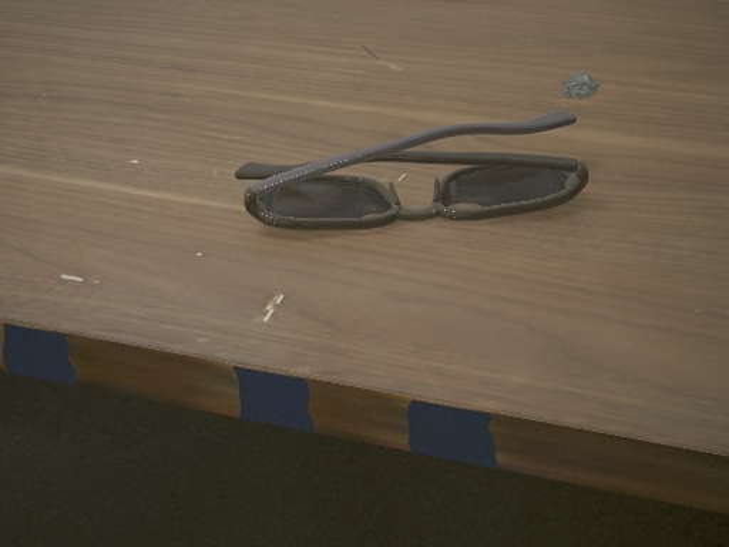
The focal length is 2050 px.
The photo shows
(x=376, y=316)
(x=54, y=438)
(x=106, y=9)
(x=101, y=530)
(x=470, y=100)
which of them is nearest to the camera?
(x=376, y=316)

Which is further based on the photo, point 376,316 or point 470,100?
point 470,100

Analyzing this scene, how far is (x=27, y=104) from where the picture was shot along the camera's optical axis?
0.955 metres

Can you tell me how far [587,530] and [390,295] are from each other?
1375 millimetres

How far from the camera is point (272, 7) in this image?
1.047 meters

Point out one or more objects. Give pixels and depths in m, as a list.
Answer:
- glasses [528, 193]: 0.834 m

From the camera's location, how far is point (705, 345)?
726 millimetres

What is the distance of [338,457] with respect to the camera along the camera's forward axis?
7.391 ft

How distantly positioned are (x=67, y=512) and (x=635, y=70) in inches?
53.80

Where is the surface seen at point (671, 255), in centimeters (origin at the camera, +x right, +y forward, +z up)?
(11.8, 78.7, 0.7)

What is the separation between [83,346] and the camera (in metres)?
0.764

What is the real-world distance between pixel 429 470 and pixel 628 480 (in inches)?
60.61

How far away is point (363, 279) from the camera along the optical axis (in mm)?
784

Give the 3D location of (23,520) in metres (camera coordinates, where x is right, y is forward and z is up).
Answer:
(-0.363, 2.183, -0.263)

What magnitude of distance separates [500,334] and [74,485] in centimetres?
155.3

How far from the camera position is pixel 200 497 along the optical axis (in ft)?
7.220

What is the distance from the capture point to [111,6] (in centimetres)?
106.3

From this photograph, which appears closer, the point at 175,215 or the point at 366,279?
the point at 366,279
